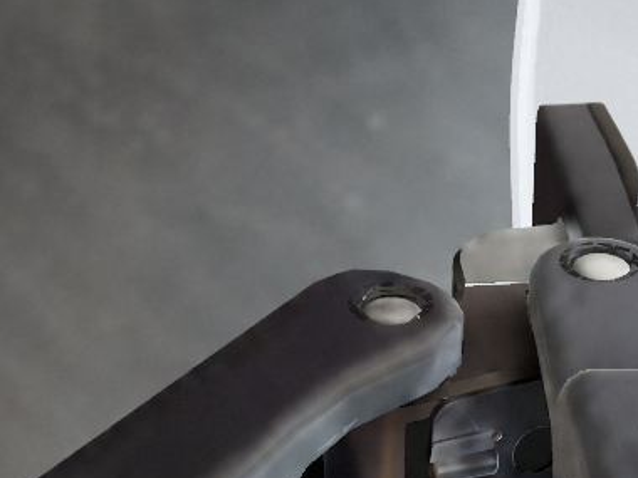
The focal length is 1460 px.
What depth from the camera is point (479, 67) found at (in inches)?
9.35

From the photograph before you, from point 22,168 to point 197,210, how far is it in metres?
0.029

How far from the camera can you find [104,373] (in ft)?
0.731

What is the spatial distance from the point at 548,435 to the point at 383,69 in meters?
0.116

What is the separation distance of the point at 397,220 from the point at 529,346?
122mm

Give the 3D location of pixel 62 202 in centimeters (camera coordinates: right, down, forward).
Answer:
(-3.6, -0.5, 20.8)

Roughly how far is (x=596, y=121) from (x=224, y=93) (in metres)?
0.074

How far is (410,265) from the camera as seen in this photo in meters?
0.247

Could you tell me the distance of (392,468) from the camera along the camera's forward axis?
11.8cm

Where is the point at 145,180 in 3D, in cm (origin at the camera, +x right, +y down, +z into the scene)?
(-2.5, -0.9, 21.3)

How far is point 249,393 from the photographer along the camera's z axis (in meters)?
0.105

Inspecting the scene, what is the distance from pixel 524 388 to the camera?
0.117 metres

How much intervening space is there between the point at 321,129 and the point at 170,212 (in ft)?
0.090

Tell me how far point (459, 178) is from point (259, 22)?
50 millimetres

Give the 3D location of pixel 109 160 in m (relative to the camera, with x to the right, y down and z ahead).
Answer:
(-0.030, -0.011, 0.209)

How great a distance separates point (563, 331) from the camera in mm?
111

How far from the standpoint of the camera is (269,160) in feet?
0.732

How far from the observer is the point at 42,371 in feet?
0.712
